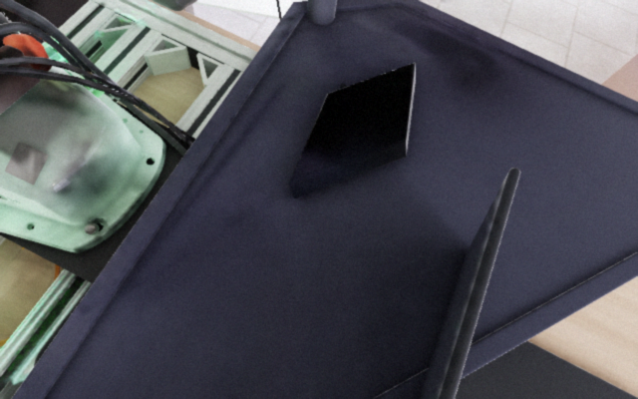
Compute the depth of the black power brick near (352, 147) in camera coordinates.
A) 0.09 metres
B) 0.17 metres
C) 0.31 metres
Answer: C) 0.31 metres
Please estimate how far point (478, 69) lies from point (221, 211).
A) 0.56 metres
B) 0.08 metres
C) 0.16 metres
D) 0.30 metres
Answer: D) 0.30 metres
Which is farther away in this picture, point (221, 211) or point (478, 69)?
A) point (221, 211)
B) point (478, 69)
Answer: B) point (478, 69)
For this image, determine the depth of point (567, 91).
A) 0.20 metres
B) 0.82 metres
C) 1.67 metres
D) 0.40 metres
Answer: D) 0.40 metres
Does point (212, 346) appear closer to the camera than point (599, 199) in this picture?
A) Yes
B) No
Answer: A) Yes
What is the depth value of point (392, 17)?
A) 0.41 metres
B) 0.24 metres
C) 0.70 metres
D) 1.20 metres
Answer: A) 0.41 metres
